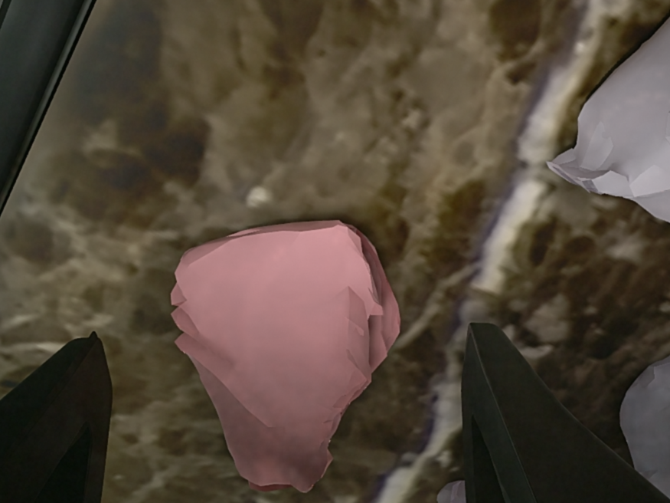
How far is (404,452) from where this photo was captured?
191mm

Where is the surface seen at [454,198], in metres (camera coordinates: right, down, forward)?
(0.020, -0.009, 0.155)

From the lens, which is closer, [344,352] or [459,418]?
[344,352]

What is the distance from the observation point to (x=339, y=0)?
13.5cm

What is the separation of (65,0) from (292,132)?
0.040m

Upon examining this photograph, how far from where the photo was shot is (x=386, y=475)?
195 millimetres

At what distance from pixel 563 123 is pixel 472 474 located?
0.057m

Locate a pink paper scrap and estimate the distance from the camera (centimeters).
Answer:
(277, 287), 15.2 centimeters

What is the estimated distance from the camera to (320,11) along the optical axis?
0.136 meters

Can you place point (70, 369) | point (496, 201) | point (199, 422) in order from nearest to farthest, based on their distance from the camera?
point (70, 369)
point (496, 201)
point (199, 422)

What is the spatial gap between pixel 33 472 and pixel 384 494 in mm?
98

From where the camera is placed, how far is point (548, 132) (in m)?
0.148

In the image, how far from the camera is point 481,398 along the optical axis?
0.133m

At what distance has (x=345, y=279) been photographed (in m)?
0.149

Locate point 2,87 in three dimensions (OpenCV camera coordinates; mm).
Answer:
(-51, -25, 141)

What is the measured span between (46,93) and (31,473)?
6.0cm

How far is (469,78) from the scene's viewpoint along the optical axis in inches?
5.61
